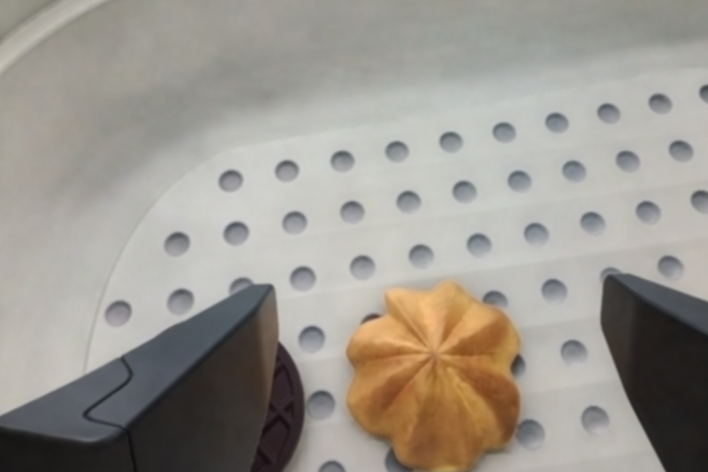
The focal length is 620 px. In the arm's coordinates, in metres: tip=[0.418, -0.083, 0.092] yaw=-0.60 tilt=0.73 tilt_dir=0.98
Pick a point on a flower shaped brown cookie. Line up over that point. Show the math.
Flower shaped brown cookie: at (457, 403)
Spot straight below the gripper: (430, 345)
Offset right in the picture ~ 0.006 m
Offset up in the picture ~ -0.013 m
Picture right, in the arm's axes = (cos(yaw), sin(yaw)) = (cos(-0.60), sin(-0.60)) = (0.825, -0.565)
Picture up, in the arm's axes = (-sin(yaw), cos(yaw)) = (0.565, 0.825)
Move = offset right * picture right + offset up * picture up = 0.006 * (0.825, -0.565) + (-0.013) * (0.565, 0.825) = (-0.002, -0.014) m
Target = tip + move = (0.418, -0.083) + (-0.002, -0.014) = (0.416, -0.097) m
Length of the move = sqrt((-0.002)**2 + (-0.014)**2) = 0.014 m
Lined up already (within 0.02 m)? 0.014 < 0.02, so yes
